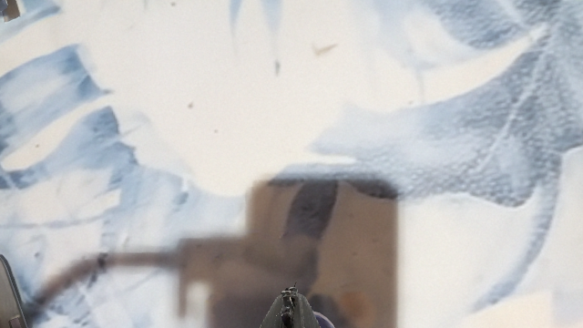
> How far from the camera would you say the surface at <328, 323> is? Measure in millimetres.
Estimated at 107 millimeters.
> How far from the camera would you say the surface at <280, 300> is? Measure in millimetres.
Estimated at 87 millimeters.
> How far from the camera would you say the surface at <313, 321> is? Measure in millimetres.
Estimated at 77 millimeters.
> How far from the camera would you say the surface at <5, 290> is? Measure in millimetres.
Estimated at 119 millimeters.
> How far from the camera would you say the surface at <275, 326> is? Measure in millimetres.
Estimated at 74 millimeters.
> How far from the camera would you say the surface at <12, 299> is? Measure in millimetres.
Estimated at 120 millimeters.
